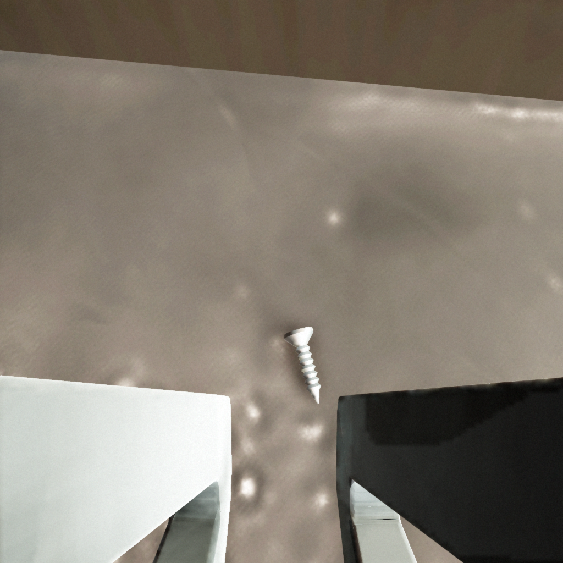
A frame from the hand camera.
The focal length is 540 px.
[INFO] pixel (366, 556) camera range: 6.1 cm
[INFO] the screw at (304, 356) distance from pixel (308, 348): 0.2 cm
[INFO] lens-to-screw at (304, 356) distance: 11.5 cm
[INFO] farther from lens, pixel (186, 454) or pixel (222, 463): Pixel (222, 463)
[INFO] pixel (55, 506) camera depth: 2.3 cm
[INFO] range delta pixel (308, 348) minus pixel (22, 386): 9.6 cm
